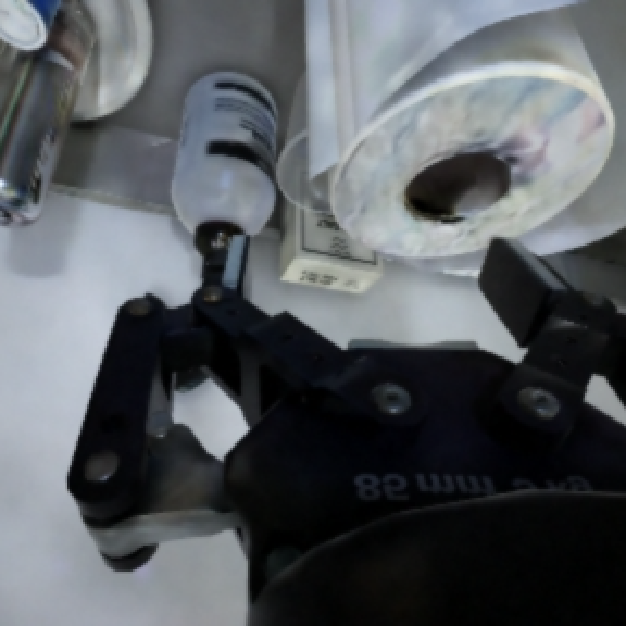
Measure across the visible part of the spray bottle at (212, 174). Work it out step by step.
Actual size: about 9.1 cm
Edge pixels: (174, 174), (273, 174)
Size in pixels = 273 - 174 = 99 px
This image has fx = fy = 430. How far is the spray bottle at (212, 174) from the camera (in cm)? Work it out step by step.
Distance from the camera = focal length * actual size / size in pixels = 430 * 9.1 / 99 = 39.5 cm
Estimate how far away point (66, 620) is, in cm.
31.8
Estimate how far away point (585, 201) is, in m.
0.216
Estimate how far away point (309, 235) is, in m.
0.441
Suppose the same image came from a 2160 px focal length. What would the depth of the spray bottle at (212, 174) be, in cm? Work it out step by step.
Distance from the camera = focal length * actual size / size in pixels = 2160 * 9.1 / 99 = 198.5 cm
